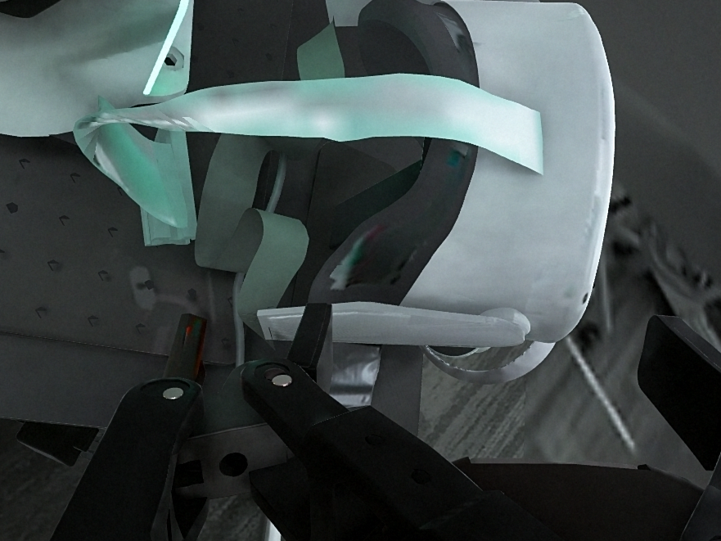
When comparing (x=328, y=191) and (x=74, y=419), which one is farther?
(x=328, y=191)

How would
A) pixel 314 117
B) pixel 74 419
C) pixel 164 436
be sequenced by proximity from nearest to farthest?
1. pixel 164 436
2. pixel 314 117
3. pixel 74 419

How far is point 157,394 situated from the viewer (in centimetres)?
10.6

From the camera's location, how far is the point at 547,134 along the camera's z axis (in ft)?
0.788

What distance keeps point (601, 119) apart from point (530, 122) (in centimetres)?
2.8

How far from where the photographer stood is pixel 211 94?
0.733 feet

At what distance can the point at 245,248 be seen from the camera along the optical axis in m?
0.342

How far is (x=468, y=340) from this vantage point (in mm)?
252

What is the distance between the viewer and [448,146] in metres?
0.240

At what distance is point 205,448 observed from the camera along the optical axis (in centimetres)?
10.9

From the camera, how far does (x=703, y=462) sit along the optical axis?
0.411ft

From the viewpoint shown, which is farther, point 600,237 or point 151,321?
point 151,321

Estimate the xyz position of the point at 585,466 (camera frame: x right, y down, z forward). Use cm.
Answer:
(3.7, 3.2, 9.4)

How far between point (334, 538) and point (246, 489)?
0.033 m

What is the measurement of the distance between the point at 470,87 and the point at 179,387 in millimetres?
167

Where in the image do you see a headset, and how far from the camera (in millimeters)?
[456,49], 254 millimeters

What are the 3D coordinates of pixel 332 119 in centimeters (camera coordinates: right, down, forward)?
(-1.1, -5.8, 22.0)

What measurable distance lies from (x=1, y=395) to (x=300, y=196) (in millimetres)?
225
